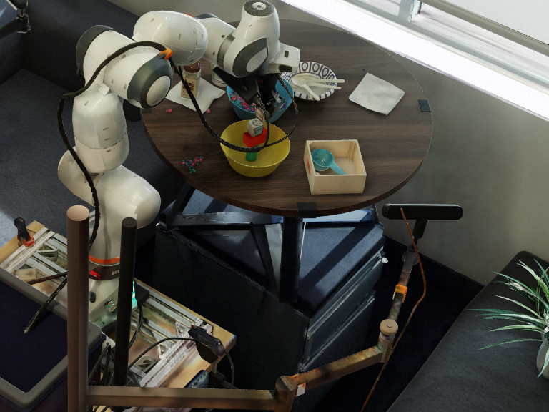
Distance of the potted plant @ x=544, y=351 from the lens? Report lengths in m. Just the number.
3.91
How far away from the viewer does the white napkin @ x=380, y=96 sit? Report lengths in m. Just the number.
3.75
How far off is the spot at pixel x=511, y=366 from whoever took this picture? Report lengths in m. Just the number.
3.96
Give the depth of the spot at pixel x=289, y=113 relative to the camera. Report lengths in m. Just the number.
3.68
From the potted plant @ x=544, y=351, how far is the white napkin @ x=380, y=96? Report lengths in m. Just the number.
0.86
